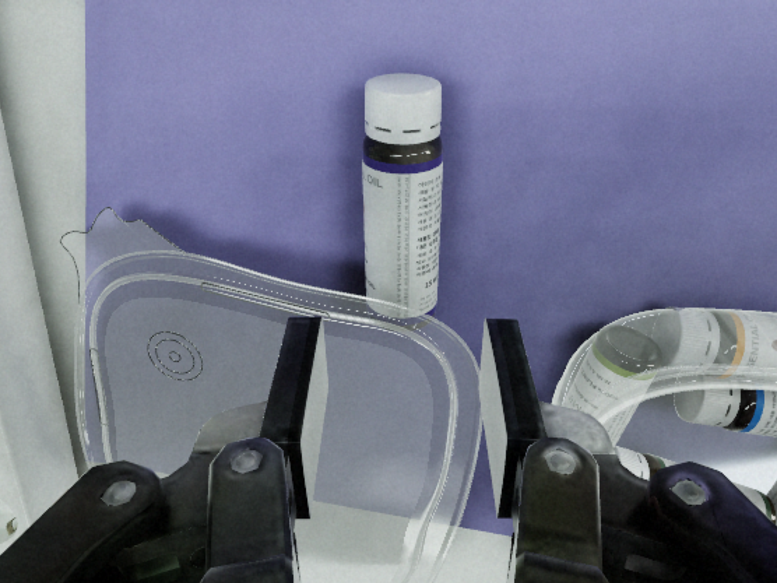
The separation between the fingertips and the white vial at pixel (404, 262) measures 0.054 metres.
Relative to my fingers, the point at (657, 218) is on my right.
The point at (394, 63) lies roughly 0.090 metres from the fingertips.
